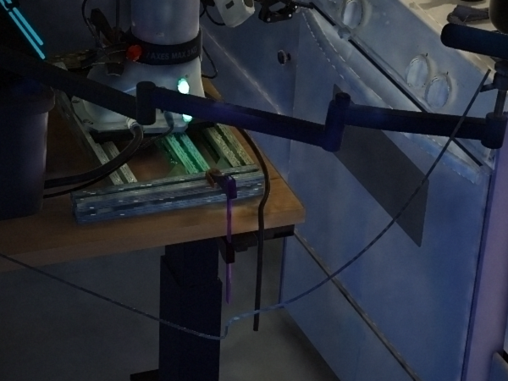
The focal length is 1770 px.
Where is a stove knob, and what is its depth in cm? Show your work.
Location: (415, 75)
Opposite edges: (411, 85), (424, 58)
Size in pixels = sqrt((424 - 411)**2 + (85 - 58)**2) = 30 px
Real size ~ 5.4 cm
Distance = focal length * real size / size in pixels = 1770 * 5.4 / 30 = 318.6 cm
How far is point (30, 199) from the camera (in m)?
2.704
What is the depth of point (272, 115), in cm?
222.1
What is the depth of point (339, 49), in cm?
335.5
